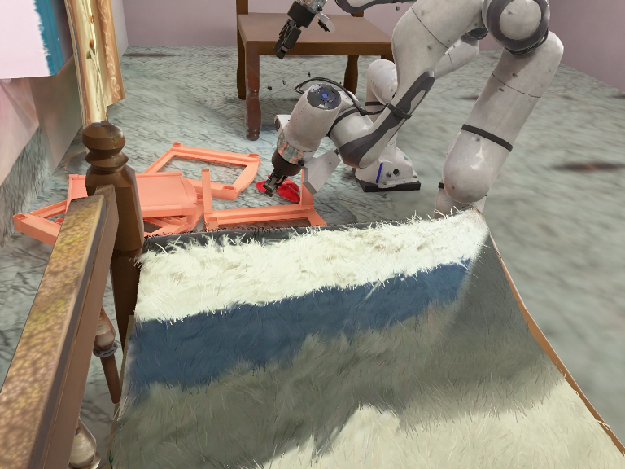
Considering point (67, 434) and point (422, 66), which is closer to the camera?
point (67, 434)

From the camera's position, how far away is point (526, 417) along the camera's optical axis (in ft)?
1.683

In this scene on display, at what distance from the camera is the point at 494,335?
1.949 ft

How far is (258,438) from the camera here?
47.0 centimetres

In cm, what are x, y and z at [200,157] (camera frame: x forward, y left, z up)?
(184.9, 41.0, 28.2)

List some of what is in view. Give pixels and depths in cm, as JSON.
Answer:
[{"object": "orange leg", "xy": [204, 182], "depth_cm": 144.3}, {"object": "beige floral curtain", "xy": [102, 57], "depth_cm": 199.8}]

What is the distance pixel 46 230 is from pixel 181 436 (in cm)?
101.2

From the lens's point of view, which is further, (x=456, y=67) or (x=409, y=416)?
(x=456, y=67)

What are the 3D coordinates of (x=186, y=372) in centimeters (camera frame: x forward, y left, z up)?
(51.2, 12.8, -14.0)

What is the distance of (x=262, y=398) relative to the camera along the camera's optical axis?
0.503m

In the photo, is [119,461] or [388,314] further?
[388,314]

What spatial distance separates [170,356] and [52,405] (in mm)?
234

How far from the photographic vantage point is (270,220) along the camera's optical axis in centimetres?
151.5

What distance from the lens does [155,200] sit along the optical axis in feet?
4.749

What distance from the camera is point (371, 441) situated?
1.576 feet

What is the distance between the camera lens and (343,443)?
0.477 m

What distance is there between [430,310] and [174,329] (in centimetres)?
30.4

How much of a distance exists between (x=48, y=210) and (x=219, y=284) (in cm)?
100.4
